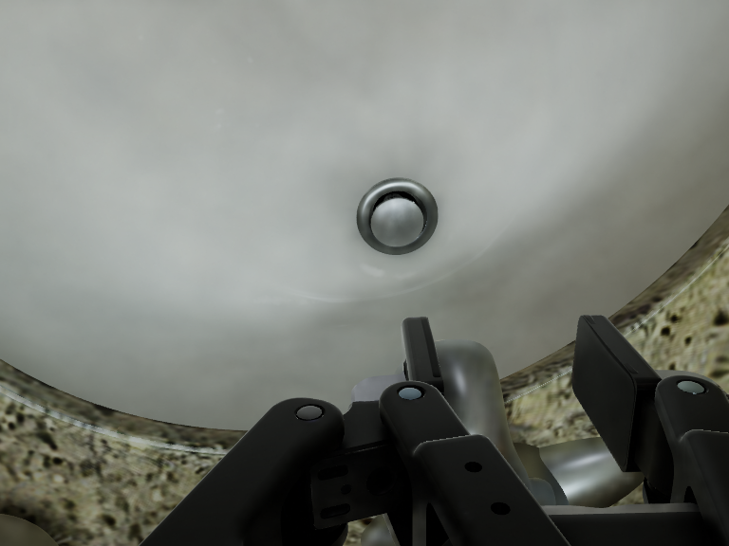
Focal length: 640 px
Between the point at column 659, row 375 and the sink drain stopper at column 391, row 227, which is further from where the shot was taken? sink drain stopper at column 391, row 227
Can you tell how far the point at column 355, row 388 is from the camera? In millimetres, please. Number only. 132
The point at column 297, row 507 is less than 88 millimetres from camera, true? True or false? false
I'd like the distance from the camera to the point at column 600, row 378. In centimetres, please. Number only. 14.6
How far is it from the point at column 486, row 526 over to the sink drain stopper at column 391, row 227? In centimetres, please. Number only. 35.8
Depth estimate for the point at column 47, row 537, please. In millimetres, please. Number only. 324
